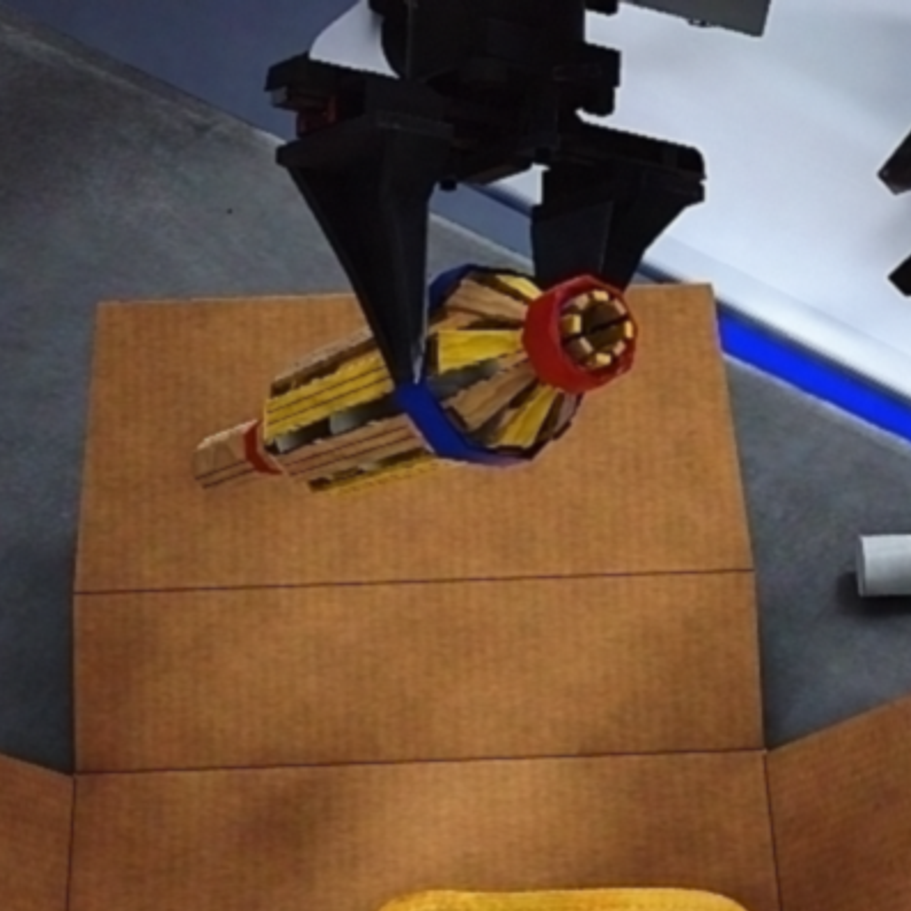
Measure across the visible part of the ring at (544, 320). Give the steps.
Real size ≈ 3.3 cm
Edges: (556, 287), (605, 385)
Size in the image = √((605 − 556)² + (385 − 287)²) = 110 px
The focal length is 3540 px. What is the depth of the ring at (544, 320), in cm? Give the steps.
Depth = focal length × real size / size in the image = 3540 × 3.3 / 110 = 106.2 cm
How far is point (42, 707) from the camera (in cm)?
130.9
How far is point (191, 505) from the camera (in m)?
1.31
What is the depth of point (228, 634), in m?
1.30
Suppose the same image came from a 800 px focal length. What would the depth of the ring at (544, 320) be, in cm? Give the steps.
Depth = focal length × real size / size in the image = 800 × 3.3 / 110 = 24.0 cm
